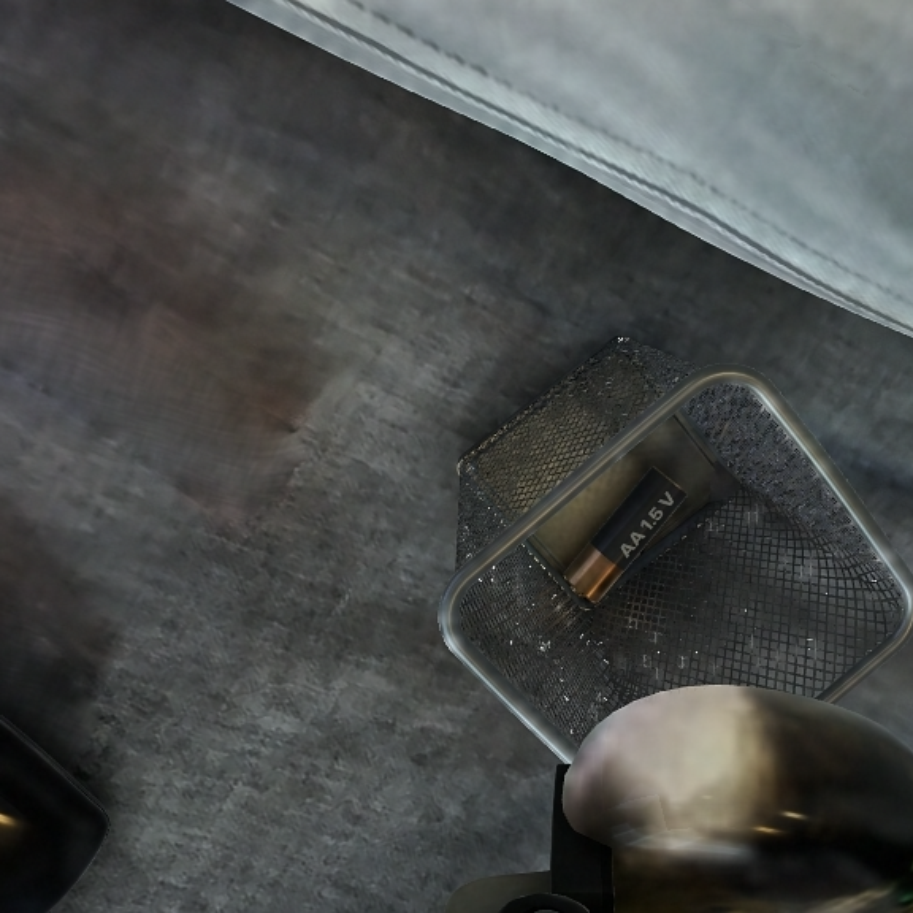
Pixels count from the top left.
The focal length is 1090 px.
* **the mesh stationery holder at (596, 468) horizontal side vs hand:** left
* **the small battery at (625, 539) side-to-side offset from the jaws:** 9 mm to the left
* **up-down alignment to the mesh stationery holder at (596, 468), tool frame:** 38 mm up
